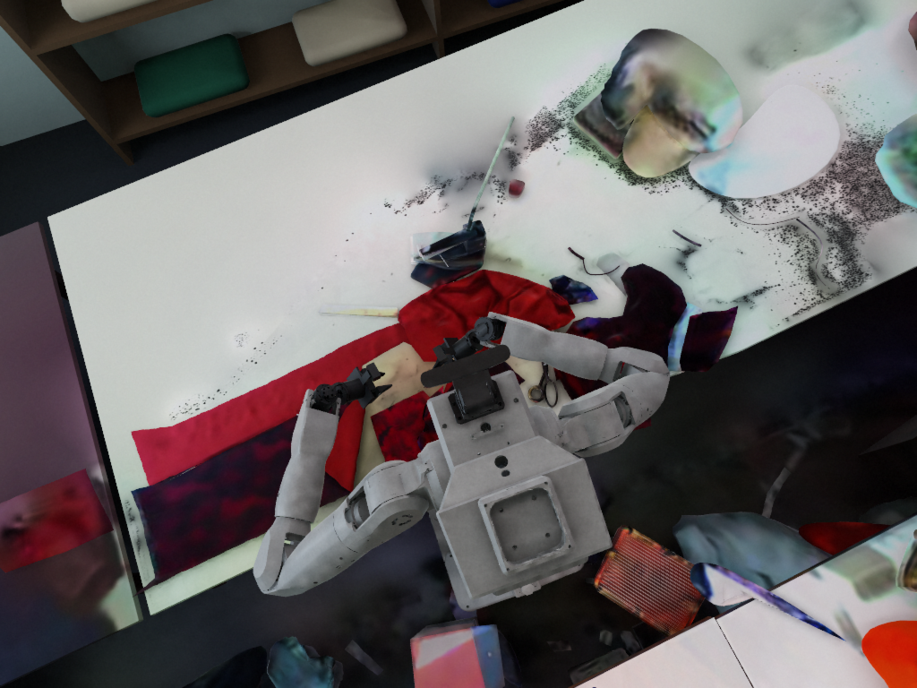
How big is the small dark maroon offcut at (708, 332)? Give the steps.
True size: about 20.2 cm
Opposite edges: (699, 371), (714, 310)
Size in the image = sqrt((714 - 699)^2 + (371 - 310)^2) = 63 px
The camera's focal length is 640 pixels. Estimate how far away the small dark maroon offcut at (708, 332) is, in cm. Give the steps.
Depth = focal length * true size / size in the image = 640 * 20.2 / 63 = 205.2 cm
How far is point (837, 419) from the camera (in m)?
2.752
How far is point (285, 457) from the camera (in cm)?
194.5
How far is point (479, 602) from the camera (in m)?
2.220
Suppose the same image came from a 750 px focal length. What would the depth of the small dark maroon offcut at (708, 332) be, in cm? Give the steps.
Depth = focal length * true size / size in the image = 750 * 20.2 / 63 = 240.5 cm
